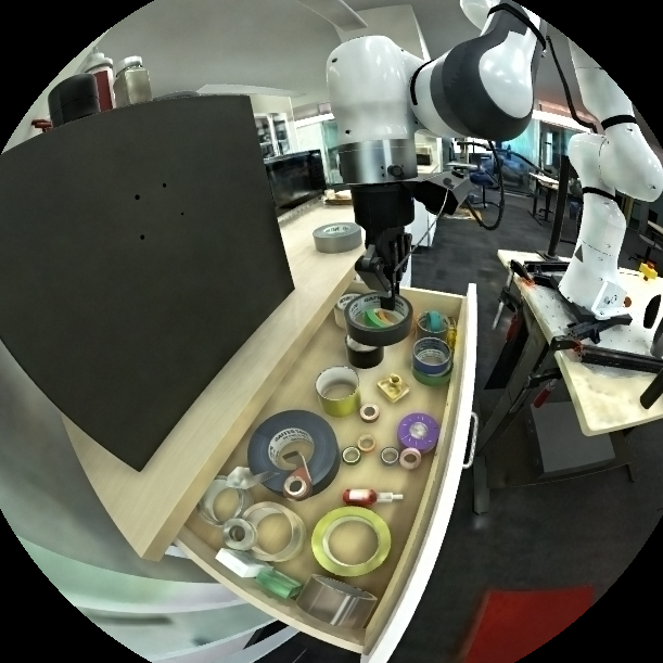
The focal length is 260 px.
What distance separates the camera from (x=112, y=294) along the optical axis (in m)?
0.212

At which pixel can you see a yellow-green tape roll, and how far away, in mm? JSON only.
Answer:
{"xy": [383, 550], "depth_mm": 251}

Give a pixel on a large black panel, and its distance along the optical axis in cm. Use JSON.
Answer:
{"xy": [120, 200], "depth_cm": 19.2}

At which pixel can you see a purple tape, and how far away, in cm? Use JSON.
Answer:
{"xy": [423, 426], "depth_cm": 41.2}

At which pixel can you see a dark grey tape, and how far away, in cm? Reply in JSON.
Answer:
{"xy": [359, 334], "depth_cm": 32.0}

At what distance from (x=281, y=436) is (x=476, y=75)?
537 millimetres

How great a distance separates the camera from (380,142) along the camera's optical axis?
8.01 inches

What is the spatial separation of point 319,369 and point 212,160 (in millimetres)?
468

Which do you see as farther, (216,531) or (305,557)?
(216,531)

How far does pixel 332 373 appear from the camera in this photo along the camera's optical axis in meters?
0.516

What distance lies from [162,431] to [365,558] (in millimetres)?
347

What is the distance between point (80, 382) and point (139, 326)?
10.0cm

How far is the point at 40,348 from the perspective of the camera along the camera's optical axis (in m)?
0.137

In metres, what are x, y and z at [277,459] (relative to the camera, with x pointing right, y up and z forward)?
(-0.099, -0.232, 0.426)

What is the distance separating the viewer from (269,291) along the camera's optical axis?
47.5 cm

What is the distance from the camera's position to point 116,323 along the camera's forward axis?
222mm

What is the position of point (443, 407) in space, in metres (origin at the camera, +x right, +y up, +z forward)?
(0.218, -0.148, 0.461)

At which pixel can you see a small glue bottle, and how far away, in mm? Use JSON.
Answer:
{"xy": [364, 495], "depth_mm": 338}

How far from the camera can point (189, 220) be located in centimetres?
28.6

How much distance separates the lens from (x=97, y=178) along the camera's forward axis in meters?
0.156

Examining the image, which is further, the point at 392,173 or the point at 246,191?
the point at 246,191

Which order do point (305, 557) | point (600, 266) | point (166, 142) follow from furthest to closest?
point (600, 266)
point (305, 557)
point (166, 142)
